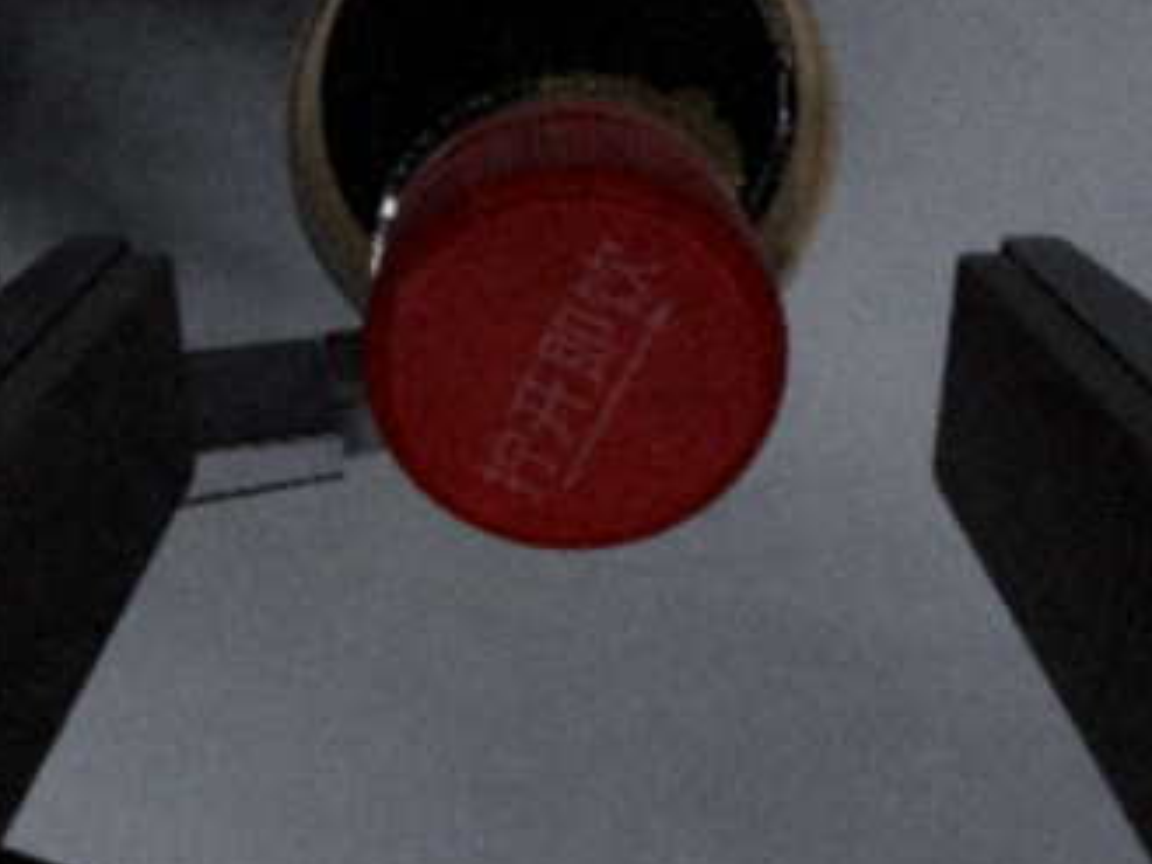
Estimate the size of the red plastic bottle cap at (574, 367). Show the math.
Actual size ≈ 3.0 cm
Opposite edges: (574, 119), (574, 548)
Apparent size = 548 - 119 = 429 px
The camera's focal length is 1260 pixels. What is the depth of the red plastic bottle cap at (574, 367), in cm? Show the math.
Depth = focal length · actual size / apparent size = 1260 · 3.0 / 429 = 8.8 cm
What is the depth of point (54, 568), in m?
0.065
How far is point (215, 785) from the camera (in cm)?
30.1
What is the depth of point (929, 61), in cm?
24.0
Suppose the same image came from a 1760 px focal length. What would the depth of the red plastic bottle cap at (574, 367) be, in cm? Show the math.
Depth = focal length · actual size / apparent size = 1760 · 3.0 / 429 = 12.3 cm
